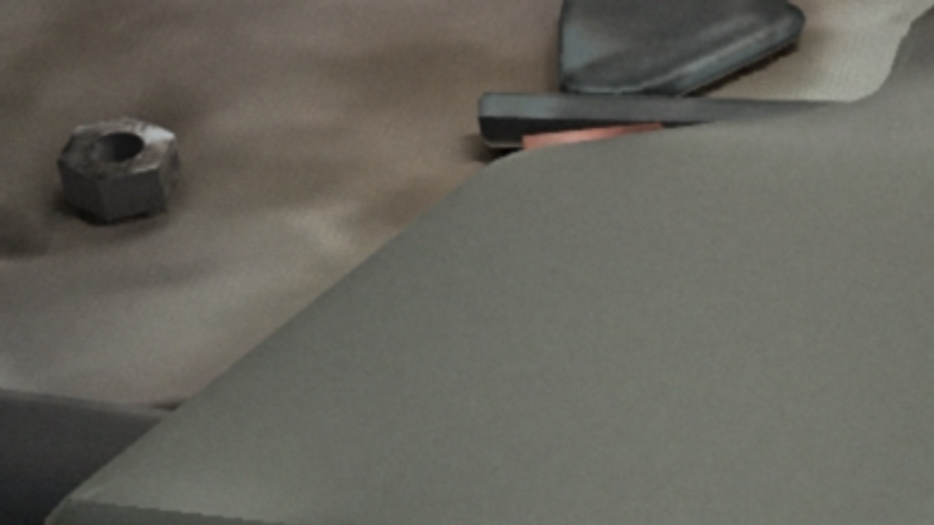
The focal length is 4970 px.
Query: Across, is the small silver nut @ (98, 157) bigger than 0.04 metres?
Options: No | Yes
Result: No
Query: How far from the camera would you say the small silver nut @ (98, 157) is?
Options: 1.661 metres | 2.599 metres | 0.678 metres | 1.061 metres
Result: 0.678 metres
